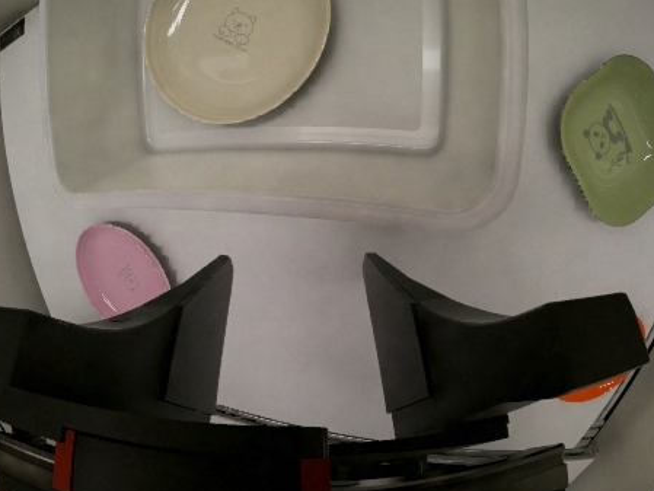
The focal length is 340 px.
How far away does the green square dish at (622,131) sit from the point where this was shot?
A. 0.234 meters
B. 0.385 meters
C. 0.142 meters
A. 0.234 meters
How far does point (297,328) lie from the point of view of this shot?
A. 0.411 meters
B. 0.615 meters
A. 0.411 meters
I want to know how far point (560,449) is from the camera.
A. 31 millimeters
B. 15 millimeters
A. 31 millimeters
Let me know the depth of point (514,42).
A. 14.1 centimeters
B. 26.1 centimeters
A. 14.1 centimeters
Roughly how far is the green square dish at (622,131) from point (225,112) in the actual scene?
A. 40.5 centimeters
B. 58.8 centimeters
A. 40.5 centimeters
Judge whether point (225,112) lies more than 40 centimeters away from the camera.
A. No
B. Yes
A. No
